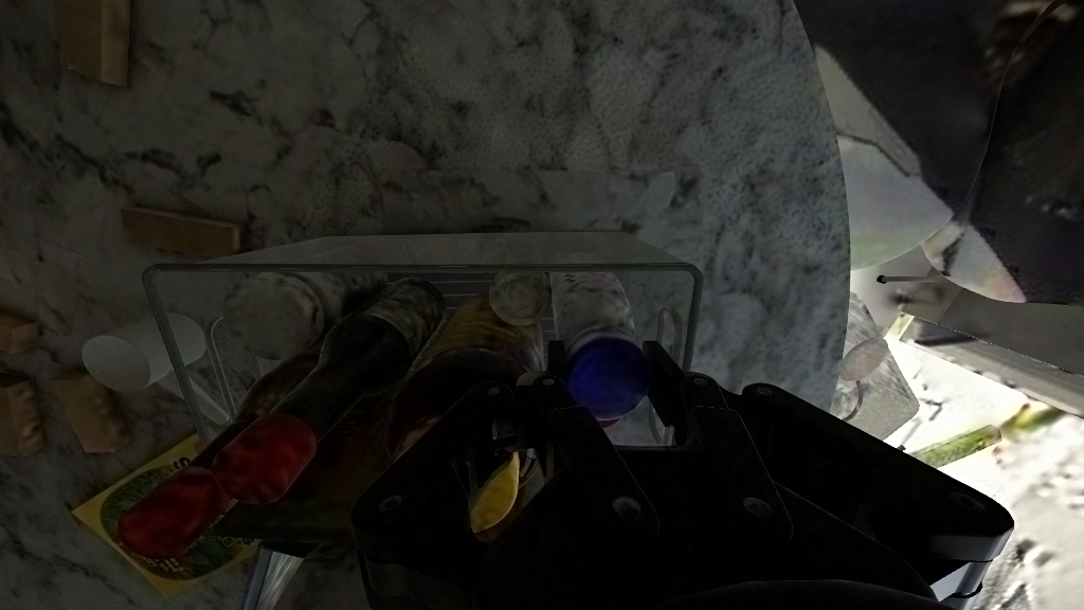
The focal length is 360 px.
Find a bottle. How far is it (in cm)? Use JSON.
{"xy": [361, 372], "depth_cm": 17.6}
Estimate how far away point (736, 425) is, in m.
0.093
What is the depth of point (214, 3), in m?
0.231
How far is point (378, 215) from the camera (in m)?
0.274
